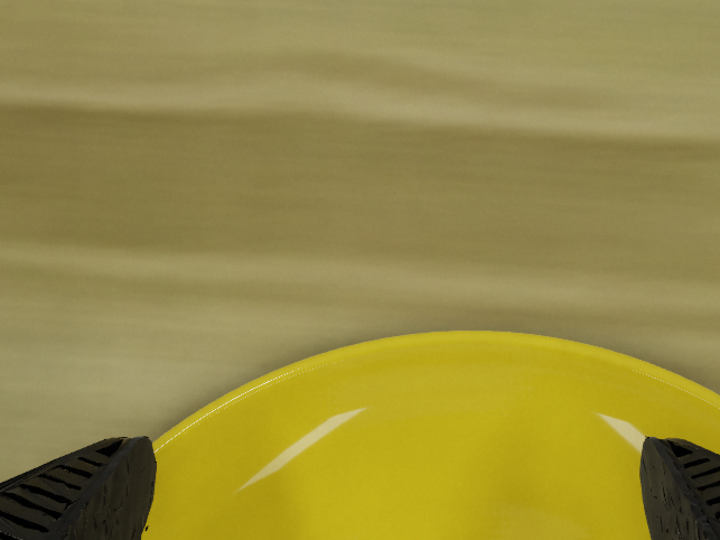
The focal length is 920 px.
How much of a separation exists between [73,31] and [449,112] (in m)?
0.097

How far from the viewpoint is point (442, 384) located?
0.189 m

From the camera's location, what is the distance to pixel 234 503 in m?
0.191

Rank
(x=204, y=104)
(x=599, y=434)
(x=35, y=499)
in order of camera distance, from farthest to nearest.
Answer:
1. (x=204, y=104)
2. (x=599, y=434)
3. (x=35, y=499)

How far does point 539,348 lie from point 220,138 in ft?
0.314

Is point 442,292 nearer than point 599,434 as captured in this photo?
No

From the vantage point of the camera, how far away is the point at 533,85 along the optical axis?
0.734 feet

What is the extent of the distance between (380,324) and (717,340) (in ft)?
0.253

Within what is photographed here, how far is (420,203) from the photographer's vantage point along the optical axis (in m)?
0.218

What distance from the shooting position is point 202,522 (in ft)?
0.624

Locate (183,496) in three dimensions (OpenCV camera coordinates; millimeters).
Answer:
(-36, 46, 189)

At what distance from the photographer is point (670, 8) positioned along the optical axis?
0.226 metres

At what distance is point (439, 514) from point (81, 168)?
119 millimetres

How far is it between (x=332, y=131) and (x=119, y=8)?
0.211 feet

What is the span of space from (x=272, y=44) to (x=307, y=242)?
0.173ft

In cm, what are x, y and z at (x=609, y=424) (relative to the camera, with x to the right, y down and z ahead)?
(5.1, 3.2, 18.5)

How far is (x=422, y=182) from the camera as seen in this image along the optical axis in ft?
0.721

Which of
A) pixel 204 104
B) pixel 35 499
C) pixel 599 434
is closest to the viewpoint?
pixel 35 499

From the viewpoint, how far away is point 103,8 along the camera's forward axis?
0.789 feet

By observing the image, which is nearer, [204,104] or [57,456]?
[57,456]

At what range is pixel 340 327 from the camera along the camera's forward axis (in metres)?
0.212

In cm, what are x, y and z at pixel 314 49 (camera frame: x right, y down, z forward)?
(-1.1, -5.4, 23.2)

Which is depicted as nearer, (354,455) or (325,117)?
(354,455)
